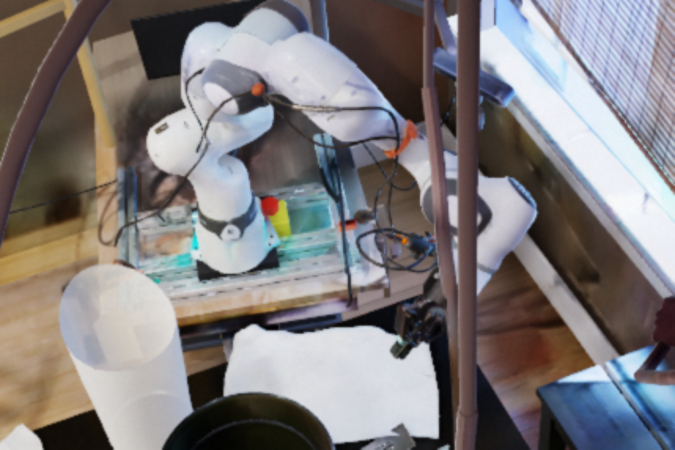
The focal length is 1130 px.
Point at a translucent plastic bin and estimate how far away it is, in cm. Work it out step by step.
Position in the image: (115, 331)
Endpoints: (80, 378), (179, 334)
Apparent size = √((179 − 80)² + (378 − 334)²) = 108 px
Physical size ≈ 18.9 cm
Distance from the camera = focal length × physical size / apparent size = 1130 × 18.9 / 108 = 197.8 cm
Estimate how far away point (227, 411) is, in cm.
182.8
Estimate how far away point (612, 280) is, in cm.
291.1
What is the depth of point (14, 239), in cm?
342.9
